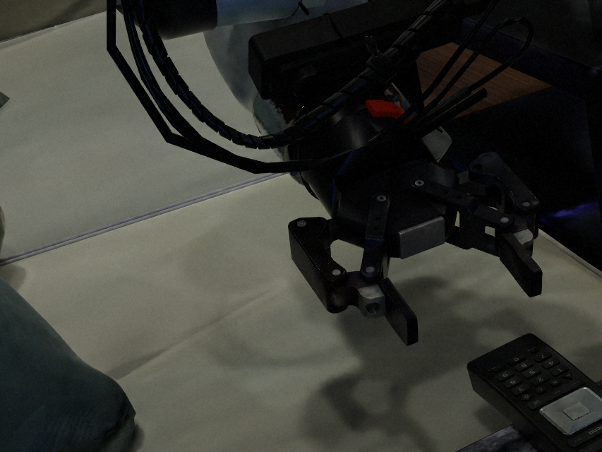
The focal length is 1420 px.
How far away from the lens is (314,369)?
3.311 feet

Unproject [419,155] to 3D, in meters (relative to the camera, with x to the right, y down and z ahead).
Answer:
(0.073, -0.044, 0.874)

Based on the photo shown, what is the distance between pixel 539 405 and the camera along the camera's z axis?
800mm

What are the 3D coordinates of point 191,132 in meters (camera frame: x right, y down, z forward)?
(-0.063, -0.054, 0.819)

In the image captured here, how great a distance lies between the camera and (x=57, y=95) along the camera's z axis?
1836 millimetres

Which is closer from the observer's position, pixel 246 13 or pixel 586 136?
pixel 246 13

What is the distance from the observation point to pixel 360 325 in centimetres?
104.9

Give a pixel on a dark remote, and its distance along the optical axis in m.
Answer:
(594, 421), 0.772 m

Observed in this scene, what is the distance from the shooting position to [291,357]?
103.3cm

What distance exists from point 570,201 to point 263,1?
4.114 ft

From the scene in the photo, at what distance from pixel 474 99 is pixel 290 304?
0.927 feet

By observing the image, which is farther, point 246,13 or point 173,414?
point 173,414

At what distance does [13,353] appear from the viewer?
94.1cm

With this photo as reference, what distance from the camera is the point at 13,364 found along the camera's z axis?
932 millimetres

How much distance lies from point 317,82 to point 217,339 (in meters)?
0.318

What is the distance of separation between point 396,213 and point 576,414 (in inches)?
6.15

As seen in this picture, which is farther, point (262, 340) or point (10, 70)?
point (10, 70)

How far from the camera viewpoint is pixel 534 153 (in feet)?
7.478
